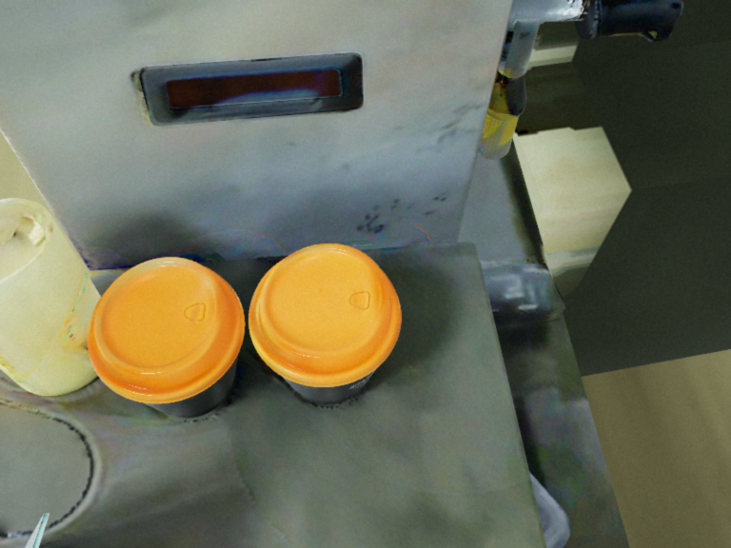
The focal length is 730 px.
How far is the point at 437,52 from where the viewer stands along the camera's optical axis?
1.286 ft

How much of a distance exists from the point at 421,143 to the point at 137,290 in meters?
0.19

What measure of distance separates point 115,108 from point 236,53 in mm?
78

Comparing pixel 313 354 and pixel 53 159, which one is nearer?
pixel 313 354

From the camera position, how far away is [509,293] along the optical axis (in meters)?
0.86

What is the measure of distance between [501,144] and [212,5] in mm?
268

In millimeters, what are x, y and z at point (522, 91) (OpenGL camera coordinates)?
(112, 130, -519)

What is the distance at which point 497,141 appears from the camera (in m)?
0.55

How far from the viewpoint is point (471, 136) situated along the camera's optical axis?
45.6 cm

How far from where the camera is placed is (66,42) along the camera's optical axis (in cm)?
35.7

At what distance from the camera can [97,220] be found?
489 millimetres

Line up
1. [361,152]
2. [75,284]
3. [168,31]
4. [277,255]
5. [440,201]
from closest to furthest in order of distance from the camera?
[168,31] → [75,284] → [361,152] → [440,201] → [277,255]

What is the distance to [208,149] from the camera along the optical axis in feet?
1.44

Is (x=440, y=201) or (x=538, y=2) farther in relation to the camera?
(x=440, y=201)

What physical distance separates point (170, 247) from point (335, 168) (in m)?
0.14

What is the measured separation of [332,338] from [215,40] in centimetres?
16.7

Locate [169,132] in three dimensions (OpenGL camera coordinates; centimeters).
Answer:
(-11.3, 8.2, -42.2)

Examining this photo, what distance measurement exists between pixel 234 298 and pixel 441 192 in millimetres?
167

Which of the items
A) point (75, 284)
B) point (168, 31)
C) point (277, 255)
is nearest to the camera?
point (168, 31)

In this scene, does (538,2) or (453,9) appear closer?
(453,9)

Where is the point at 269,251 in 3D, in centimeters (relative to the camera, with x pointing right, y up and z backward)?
(-7.2, 1.7, -54.9)

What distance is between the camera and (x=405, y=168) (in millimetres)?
478

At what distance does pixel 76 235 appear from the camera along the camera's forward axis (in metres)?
0.50
